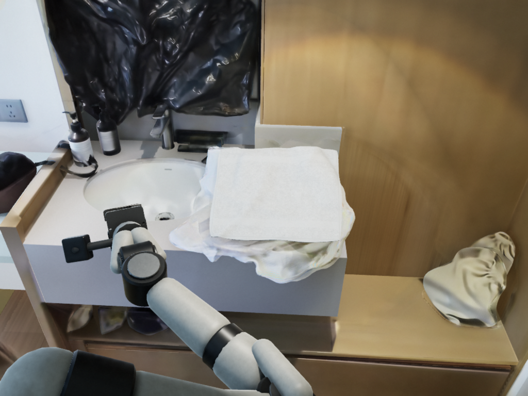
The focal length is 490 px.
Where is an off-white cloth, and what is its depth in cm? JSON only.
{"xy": [457, 282], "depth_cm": 157.1}
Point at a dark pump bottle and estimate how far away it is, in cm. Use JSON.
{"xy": [78, 143], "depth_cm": 146.2}
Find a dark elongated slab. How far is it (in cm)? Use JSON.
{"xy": [193, 150], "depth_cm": 158.6}
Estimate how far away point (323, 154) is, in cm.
127.3
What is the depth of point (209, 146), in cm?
160.2
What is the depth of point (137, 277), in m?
0.685
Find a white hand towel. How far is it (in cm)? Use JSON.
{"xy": [291, 192], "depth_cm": 122.0}
